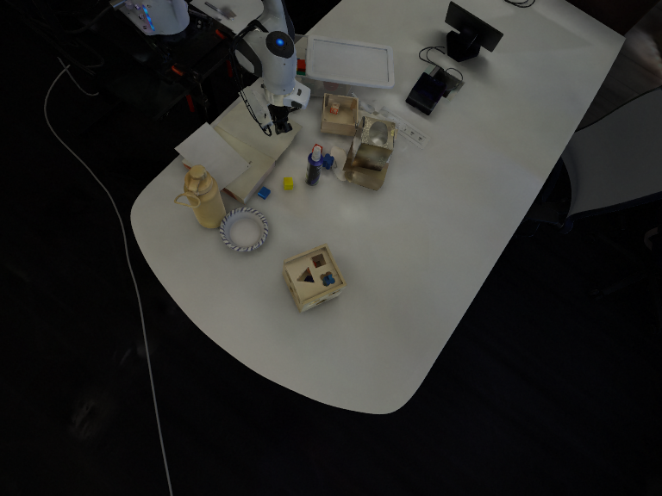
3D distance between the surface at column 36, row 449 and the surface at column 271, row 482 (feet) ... 3.3
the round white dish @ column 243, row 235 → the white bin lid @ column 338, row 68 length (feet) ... 2.3
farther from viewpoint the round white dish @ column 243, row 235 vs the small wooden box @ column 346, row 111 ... small wooden box
